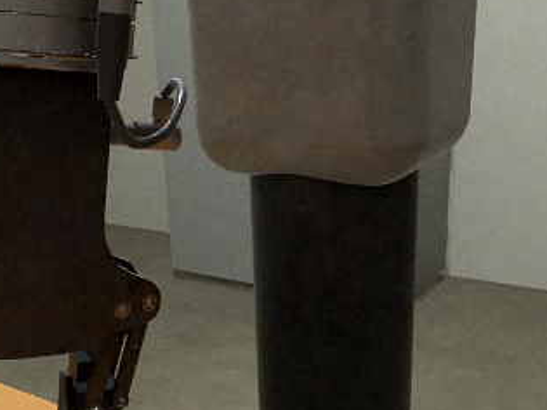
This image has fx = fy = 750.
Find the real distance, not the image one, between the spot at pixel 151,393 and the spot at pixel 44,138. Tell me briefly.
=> Estimated: 1894 millimetres.
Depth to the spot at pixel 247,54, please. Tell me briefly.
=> 527 millimetres or so.
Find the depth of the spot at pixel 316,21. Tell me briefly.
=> Roughly 495 millimetres from the viewpoint.
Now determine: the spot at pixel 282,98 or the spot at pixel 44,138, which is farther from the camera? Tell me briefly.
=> The spot at pixel 282,98, by depth.
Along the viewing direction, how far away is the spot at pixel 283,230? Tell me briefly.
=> I'd estimate 565 millimetres.
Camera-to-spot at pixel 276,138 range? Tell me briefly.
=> 531 millimetres.
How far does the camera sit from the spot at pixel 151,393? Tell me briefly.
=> About 2023 millimetres.
